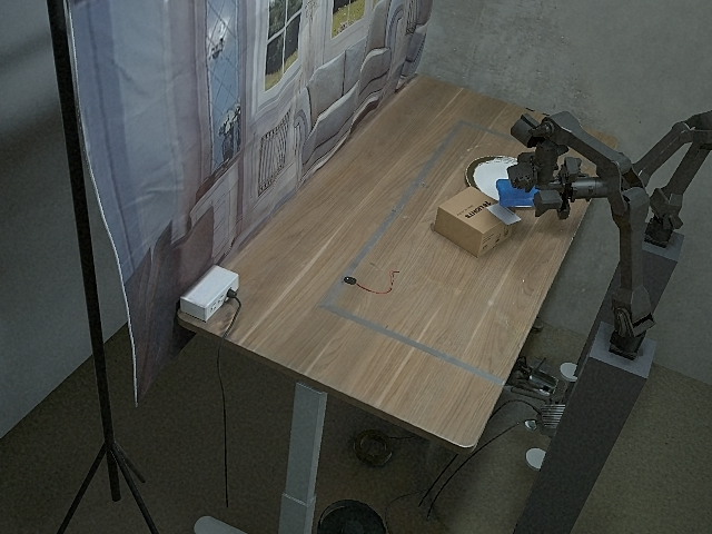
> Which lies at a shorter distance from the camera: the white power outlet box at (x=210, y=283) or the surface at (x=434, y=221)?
The white power outlet box at (x=210, y=283).
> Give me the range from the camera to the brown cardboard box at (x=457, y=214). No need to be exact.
Approximately 2.2 metres.
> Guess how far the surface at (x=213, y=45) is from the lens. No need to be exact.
Approximately 1.6 metres.
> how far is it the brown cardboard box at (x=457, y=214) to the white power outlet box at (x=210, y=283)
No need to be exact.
Approximately 0.7 metres.
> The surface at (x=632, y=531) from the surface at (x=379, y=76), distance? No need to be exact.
Approximately 1.6 metres.
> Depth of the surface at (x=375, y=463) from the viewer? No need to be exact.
Approximately 2.7 metres.
